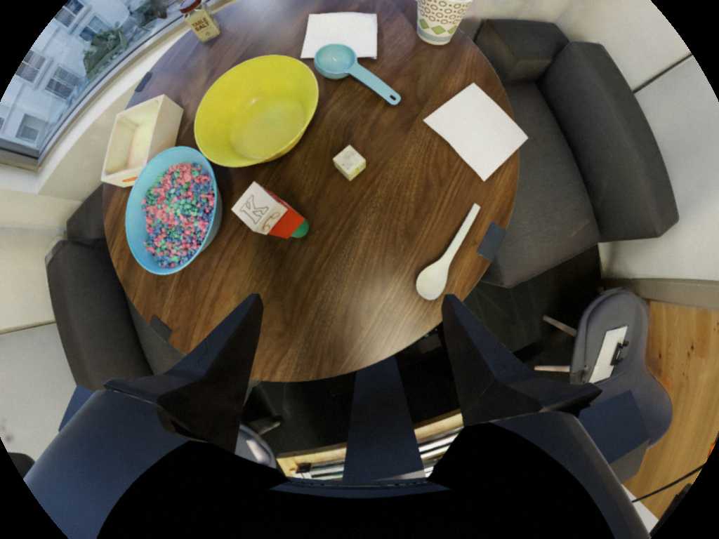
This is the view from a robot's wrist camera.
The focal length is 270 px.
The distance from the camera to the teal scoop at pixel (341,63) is 13.2 in.
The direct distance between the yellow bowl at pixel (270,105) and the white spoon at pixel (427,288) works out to 13.7 in.
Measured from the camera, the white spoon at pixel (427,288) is 13.4 in away.
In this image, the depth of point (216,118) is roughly 12.4 in.
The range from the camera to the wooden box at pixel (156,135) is 11.9 in.
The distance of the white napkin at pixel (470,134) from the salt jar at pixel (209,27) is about 20.2 in.
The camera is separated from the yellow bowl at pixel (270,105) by 13.5 in.
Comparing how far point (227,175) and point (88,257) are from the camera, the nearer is point (227,175).
